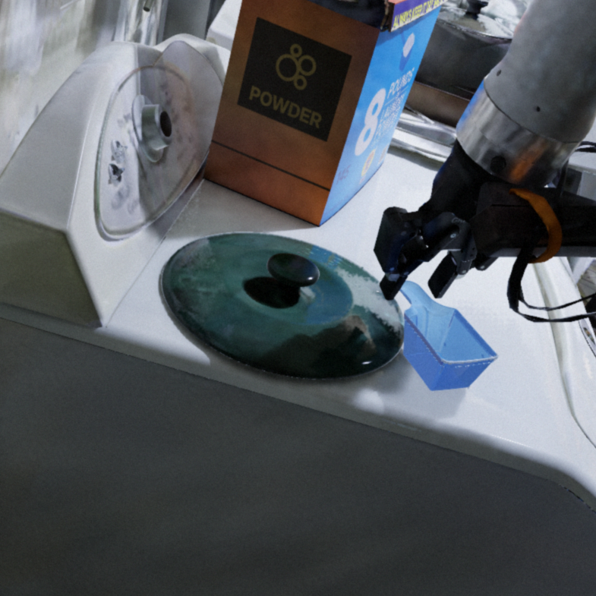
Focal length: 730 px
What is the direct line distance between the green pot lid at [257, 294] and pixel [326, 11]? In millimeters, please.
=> Pixel [326, 11] lies at a distance from the green pot lid at [257, 294] of about 320mm.
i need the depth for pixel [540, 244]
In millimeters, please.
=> The z-distance from the camera to pixel [540, 244] is 547mm.
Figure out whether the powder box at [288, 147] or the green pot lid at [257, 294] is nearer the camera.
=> Comparing the green pot lid at [257, 294] with the powder box at [288, 147], the nearer to the camera is the green pot lid.
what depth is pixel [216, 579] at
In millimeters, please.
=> The range from the camera to pixel [216, 579] is 769mm.
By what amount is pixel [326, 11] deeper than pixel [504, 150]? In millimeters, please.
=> The depth of pixel [326, 11] exceeds that of pixel [504, 150] by 227mm.
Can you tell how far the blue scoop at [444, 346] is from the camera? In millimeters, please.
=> The blue scoop at [444, 346] appears at a camera distance of 715mm.
